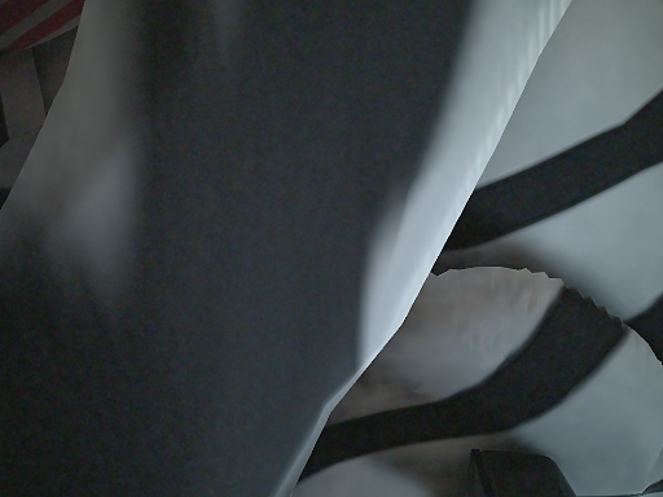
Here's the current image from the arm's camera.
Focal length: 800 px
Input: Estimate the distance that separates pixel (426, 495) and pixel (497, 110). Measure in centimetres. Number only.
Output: 6.5
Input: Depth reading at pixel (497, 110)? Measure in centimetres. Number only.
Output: 3.5
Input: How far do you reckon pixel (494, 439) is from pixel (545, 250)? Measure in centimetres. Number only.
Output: 2.1
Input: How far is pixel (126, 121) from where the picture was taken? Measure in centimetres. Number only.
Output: 2.0
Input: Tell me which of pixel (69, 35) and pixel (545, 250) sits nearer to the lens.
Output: pixel (545, 250)
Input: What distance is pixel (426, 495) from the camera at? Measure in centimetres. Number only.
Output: 9.0
